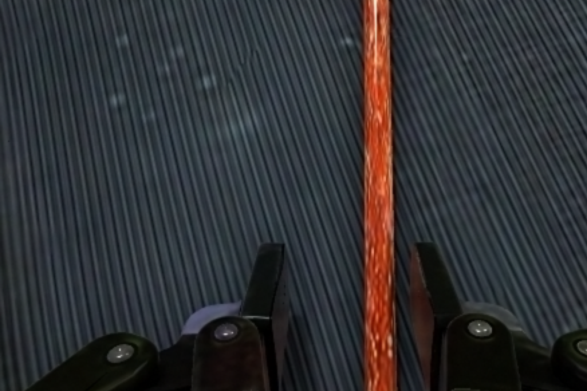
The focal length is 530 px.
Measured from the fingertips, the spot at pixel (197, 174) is 6.1 centimetres away.
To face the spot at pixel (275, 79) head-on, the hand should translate 2.6 centimetres to the left and 4.2 centimetres up.
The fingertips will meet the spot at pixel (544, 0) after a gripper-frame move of 7.0 centimetres to the right, 6.7 centimetres up and 7.6 centimetres forward.
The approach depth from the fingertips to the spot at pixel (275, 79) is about 5.5 centimetres.
